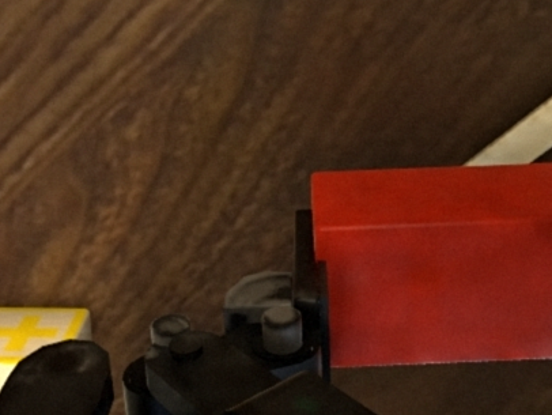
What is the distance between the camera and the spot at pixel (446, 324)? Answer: about 15.1cm
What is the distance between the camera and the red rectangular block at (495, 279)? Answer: about 14.7cm
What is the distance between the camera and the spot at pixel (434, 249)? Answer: about 14.5cm
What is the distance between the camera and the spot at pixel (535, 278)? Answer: about 14.7cm
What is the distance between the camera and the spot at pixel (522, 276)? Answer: about 14.7cm
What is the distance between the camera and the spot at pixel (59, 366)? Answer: about 11.5cm
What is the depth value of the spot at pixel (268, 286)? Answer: about 13.9cm
